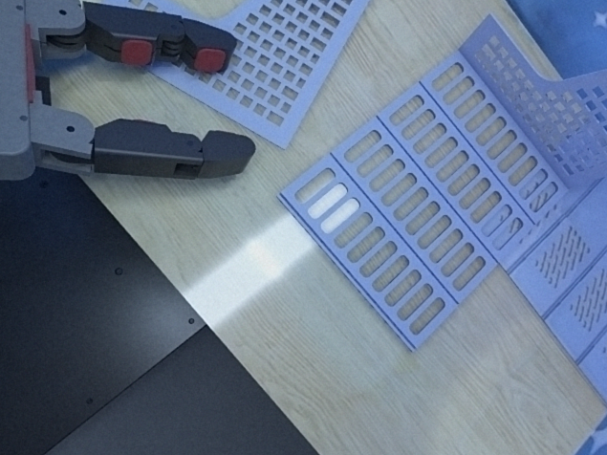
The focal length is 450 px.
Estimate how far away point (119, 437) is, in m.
1.110
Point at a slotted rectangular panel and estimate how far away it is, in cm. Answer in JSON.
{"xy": [415, 167], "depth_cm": 58.4}
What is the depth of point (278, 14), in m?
0.554
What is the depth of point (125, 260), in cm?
77.9
